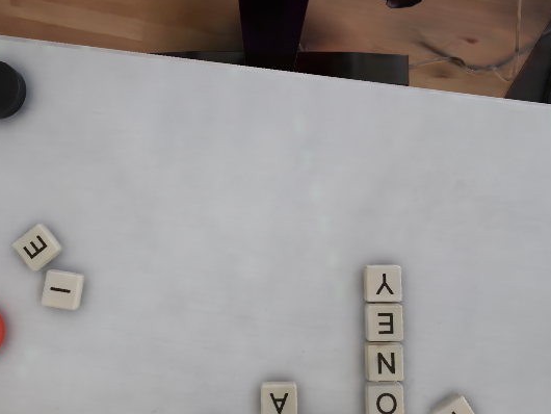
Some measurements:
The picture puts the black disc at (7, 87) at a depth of 16.7 cm.
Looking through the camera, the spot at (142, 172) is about 17.3 cm away.
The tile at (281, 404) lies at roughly 16.3 cm from the camera.
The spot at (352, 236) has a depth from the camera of 17.6 cm.
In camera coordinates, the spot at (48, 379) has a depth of 16.3 cm.
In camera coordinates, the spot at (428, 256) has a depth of 17.8 cm.
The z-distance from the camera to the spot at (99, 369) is 16.5 cm.
